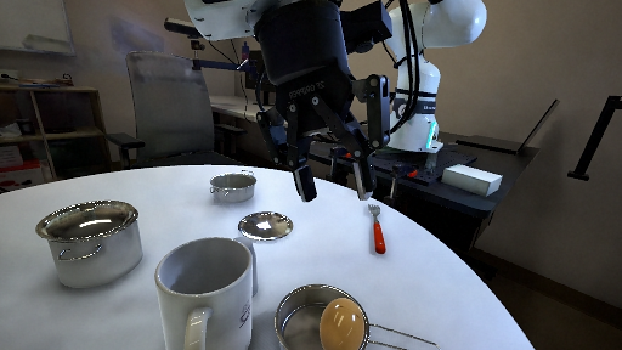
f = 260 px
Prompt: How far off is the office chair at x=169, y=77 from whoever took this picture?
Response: 1.408m

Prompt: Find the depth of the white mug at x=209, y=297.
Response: 0.201m

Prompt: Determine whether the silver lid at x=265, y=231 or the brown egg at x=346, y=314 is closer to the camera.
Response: the brown egg

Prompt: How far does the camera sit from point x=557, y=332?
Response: 1.198m

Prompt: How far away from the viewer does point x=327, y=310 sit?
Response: 0.265m

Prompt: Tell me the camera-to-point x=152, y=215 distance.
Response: 0.481m

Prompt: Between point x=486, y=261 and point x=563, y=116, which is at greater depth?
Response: point x=486, y=261

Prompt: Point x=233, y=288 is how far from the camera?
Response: 0.213m

